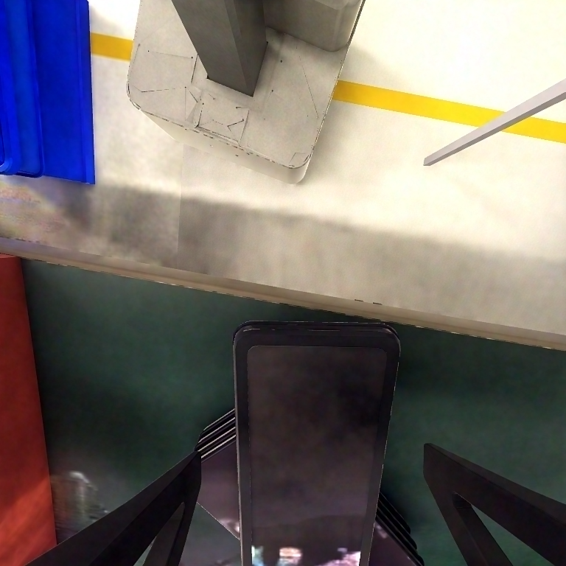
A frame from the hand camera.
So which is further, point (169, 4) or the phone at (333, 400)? Point (169, 4)
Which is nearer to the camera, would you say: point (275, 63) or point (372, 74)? Point (275, 63)
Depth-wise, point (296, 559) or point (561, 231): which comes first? Point (296, 559)
